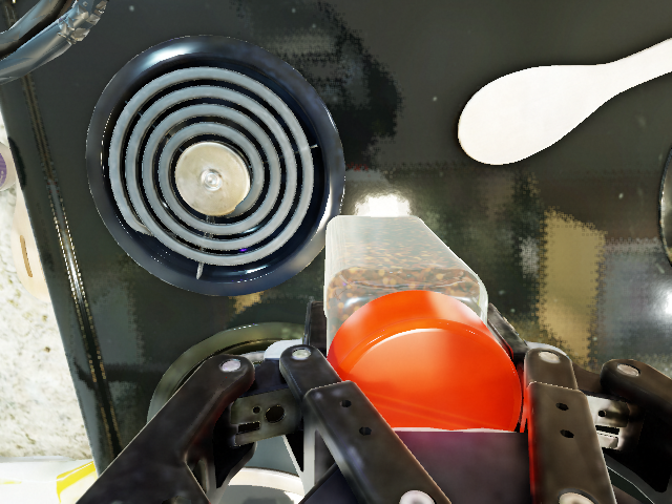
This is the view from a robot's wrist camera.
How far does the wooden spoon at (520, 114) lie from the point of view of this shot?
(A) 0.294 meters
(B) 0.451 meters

A

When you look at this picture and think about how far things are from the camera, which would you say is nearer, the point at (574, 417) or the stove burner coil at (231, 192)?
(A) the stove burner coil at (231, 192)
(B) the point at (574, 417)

B

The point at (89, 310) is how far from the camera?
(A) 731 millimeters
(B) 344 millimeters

B

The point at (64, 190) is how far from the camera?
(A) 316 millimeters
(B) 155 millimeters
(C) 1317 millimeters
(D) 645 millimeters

A

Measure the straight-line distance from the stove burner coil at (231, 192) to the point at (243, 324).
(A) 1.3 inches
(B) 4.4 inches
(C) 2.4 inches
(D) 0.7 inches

B

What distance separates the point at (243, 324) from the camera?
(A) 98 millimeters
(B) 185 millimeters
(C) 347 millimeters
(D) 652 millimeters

C

